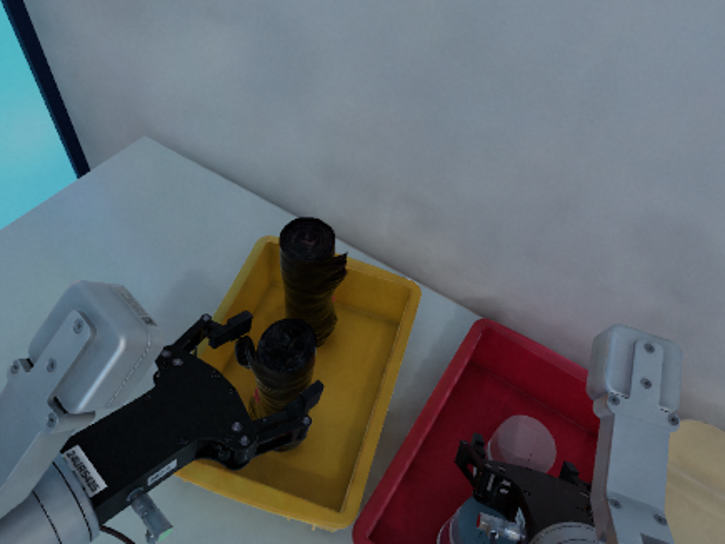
Guess how far the black roll at (x=300, y=279) is from the lens. (in millimeters)
448

Which is the more distant of the spot at (x=492, y=77) and the spot at (x=627, y=39)?
spot at (x=492, y=77)

I'm trying to tell which is farther from the camera, the spot at (x=674, y=7) or the spot at (x=235, y=489).
spot at (x=235, y=489)

Depth of the spot at (x=510, y=5) from the viewer (millimeters)?
363

Is the spot at (x=539, y=69) at less than 300 mm from the camera?
No.

distance camera the spot at (x=172, y=438)
(in millimeters)
309

